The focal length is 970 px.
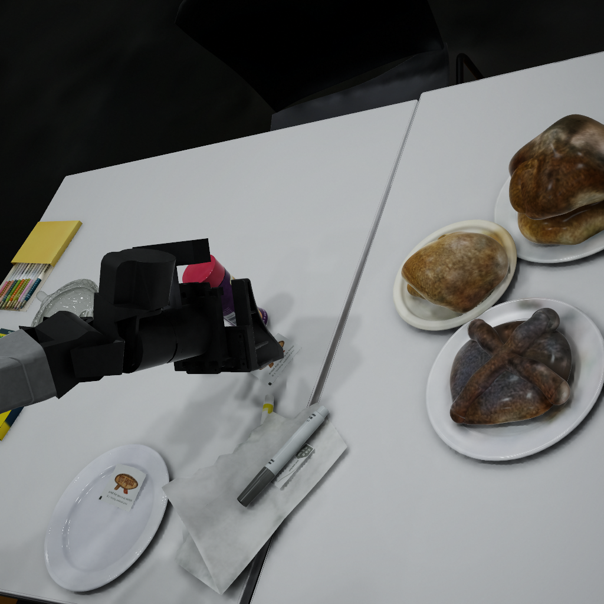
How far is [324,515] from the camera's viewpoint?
39.18 inches

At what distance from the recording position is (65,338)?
926 millimetres

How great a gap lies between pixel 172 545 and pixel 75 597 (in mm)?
139

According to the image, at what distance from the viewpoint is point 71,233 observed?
64.53 inches

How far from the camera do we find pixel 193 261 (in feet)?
3.312

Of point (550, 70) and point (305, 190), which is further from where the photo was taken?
point (305, 190)

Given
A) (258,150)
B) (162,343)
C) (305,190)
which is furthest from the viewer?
(258,150)

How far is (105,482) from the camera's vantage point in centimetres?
121.1

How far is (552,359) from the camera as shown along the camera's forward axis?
36.17 inches

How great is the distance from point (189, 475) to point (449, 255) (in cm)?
40.0

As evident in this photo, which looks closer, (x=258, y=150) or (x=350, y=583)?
(x=350, y=583)

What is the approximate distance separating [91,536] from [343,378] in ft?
1.193

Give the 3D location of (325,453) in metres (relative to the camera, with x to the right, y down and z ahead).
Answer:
(0.025, 0.161, 1.038)

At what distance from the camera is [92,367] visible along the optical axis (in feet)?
3.068

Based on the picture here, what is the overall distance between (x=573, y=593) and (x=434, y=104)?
2.358 feet

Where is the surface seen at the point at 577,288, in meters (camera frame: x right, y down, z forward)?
(0.281, -0.014, 0.992)

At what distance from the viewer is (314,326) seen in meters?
1.177
